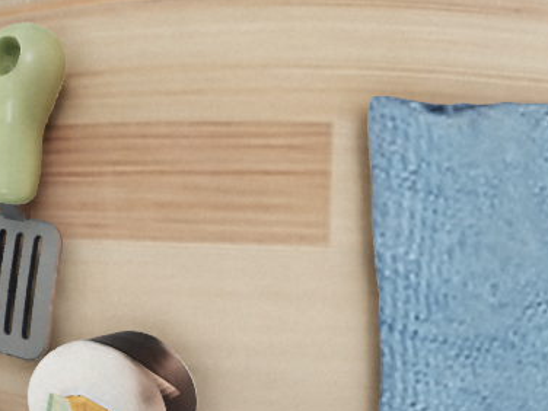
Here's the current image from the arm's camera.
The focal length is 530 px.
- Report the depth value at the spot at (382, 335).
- 119 millimeters
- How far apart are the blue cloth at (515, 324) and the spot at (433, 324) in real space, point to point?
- 21 millimeters
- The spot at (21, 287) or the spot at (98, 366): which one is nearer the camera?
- the spot at (98, 366)
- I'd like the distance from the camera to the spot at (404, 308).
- 118 millimeters
